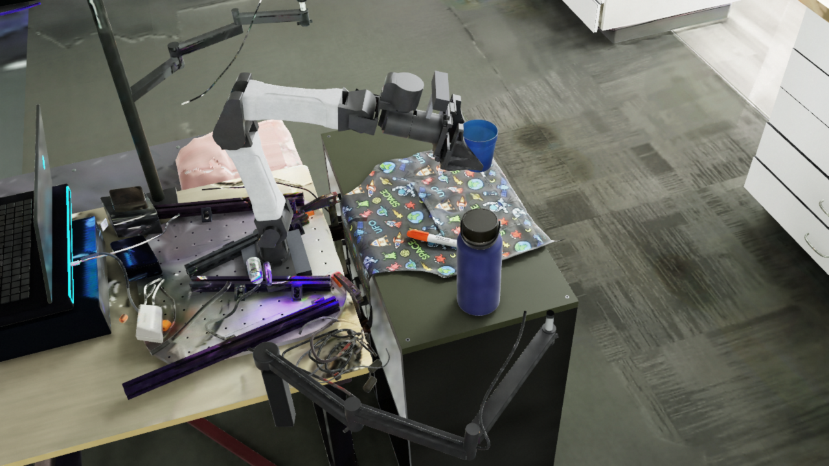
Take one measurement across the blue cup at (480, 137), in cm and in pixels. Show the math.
Physical size ≈ 10.3 cm
Edge pixels: (479, 119), (482, 172)
Size in the image = √((482 - 479)² + (172 - 119)²) = 53 px
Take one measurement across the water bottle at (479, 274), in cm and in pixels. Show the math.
Physical size ≈ 8.9 cm
Edge pixels: (456, 274), (501, 274)
Size in the image = 501 - 456 = 45 px
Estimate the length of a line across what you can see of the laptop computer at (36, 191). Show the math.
Physical size ≈ 46.5 cm
Edge pixels: (36, 104), (36, 317)
Size in the image = 317 - 104 = 213 px
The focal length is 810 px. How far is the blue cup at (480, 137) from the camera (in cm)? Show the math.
Distance = focal length × physical size / size in the image = 810 × 10.3 / 53 = 157.4 cm
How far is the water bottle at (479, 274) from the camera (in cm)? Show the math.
Distance = focal length × physical size / size in the image = 810 × 8.9 / 45 = 160.2 cm
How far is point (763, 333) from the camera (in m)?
2.563
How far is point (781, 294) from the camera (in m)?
2.674
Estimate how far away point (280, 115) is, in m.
1.519
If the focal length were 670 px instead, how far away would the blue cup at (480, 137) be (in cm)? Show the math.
Distance = focal length × physical size / size in the image = 670 × 10.3 / 53 = 130.2 cm
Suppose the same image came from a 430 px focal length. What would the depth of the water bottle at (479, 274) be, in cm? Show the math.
Distance = focal length × physical size / size in the image = 430 × 8.9 / 45 = 85.0 cm
